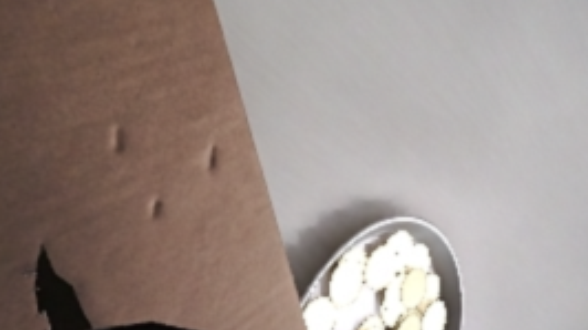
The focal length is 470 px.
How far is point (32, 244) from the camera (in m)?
0.112
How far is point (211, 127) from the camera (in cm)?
14.1
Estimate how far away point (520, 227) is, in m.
0.510
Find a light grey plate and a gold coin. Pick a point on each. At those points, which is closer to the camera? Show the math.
Light grey plate: at (443, 258), depth ≈ 39.3 cm
Gold coin: at (374, 277), depth ≈ 34.3 cm
Compare the depths: 34.3 < 39.3
Answer: gold coin
